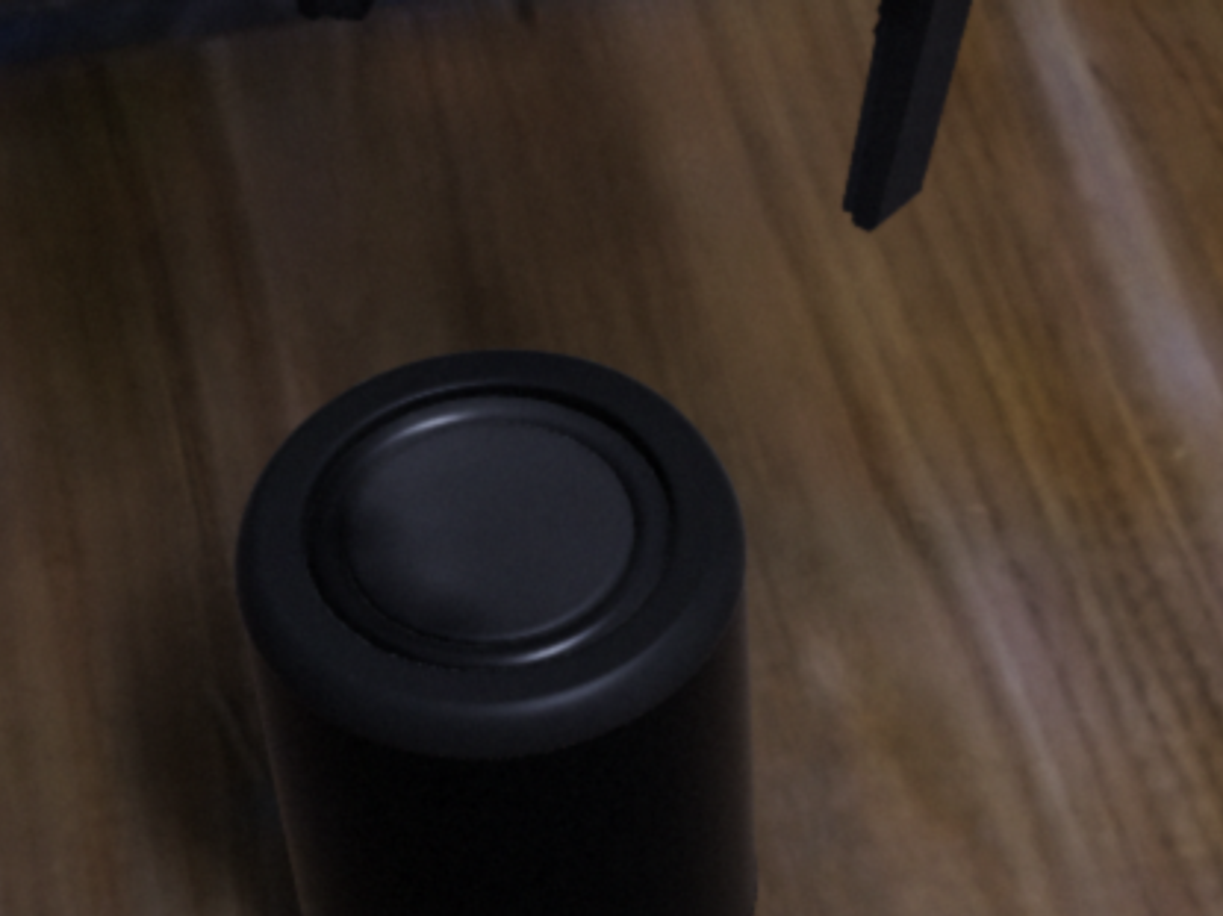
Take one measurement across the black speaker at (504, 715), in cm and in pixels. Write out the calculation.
True size ≈ 7.7 cm
Edges: (271, 763), (751, 665)
Apparent size = √((751 - 271)² + (763 - 665)²) = 490 px
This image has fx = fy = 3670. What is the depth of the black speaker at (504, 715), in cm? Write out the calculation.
Depth = focal length × true size / apparent size = 3670 × 7.7 / 490 = 57.7 cm
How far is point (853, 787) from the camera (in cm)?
66.3
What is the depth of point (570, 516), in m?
0.567
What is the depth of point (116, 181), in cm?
75.0
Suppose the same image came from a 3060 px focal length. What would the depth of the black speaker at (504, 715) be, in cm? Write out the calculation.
Depth = focal length × true size / apparent size = 3060 × 7.7 / 490 = 48.1 cm
